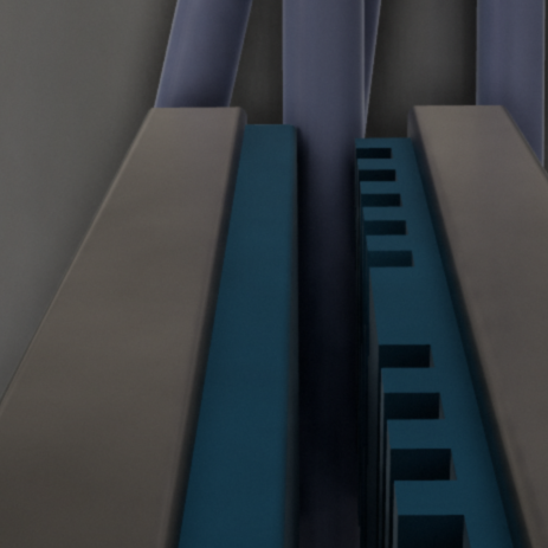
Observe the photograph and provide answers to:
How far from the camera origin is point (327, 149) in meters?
0.077

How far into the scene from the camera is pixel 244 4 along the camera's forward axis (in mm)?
87

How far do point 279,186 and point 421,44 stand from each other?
0.035 m

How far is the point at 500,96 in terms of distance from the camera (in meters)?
0.093

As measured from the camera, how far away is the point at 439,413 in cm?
4.7

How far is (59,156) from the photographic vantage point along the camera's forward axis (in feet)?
0.324

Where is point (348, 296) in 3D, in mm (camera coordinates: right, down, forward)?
(4, 1, 78)

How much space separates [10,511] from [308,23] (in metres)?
0.046

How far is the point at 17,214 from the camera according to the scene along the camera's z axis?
9.9cm

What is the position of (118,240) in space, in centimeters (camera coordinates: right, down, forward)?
(-0.7, -0.1, 5.8)

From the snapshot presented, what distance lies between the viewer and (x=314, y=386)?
0.254 ft

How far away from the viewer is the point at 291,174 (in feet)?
0.225

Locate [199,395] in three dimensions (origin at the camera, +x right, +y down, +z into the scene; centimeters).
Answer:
(-0.3, 0.4, 4.5)

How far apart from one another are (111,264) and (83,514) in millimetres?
19

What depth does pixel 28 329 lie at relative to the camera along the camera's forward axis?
0.099m
